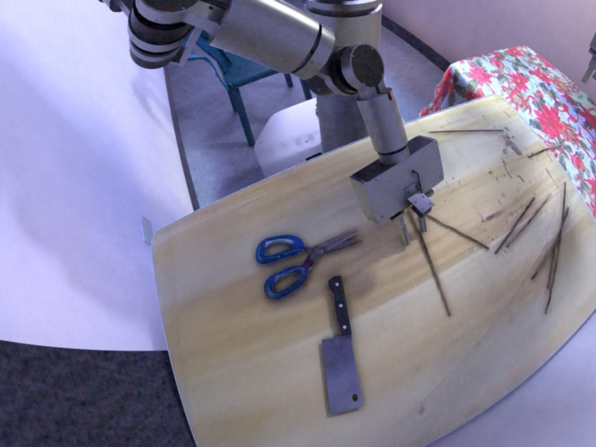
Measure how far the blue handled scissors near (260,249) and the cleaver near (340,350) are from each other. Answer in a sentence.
My estimate is 8.8 in.
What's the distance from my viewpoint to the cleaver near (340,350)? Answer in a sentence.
It's roughly 16.4 in from the lens.
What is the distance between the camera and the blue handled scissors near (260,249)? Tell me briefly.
Approximately 19.6 in.
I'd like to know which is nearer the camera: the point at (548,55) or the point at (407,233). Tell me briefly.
The point at (407,233), I think.
